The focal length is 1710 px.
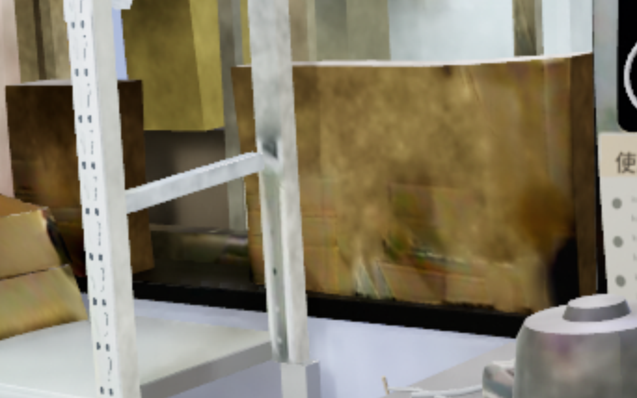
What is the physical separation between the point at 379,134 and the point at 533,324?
61.6 centimetres

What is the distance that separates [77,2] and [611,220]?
2.409 feet

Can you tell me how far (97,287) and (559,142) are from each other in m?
0.640

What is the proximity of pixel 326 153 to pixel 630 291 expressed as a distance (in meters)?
0.538

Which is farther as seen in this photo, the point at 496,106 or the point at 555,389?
the point at 496,106

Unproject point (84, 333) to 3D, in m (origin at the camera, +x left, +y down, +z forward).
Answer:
(0.362, 0.209, 2.629)

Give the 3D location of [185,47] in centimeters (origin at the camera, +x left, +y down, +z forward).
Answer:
(22.3, -25.5, 287.2)

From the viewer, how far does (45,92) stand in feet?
9.232

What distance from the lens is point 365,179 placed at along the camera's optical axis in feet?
8.249

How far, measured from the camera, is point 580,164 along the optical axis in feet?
7.597

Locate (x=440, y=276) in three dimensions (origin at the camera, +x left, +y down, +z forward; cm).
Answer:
(-17.3, 11.0, 246.3)

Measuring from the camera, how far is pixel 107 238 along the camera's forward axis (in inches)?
86.00

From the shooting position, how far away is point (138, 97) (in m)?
2.819

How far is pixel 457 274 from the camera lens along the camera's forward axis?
244.6cm

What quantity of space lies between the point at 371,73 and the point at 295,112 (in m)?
0.158

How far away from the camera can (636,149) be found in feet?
7.201

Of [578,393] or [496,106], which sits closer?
[578,393]

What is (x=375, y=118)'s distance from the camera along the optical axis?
248.7 cm

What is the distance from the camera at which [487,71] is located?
2357 millimetres

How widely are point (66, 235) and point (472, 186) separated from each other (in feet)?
2.502
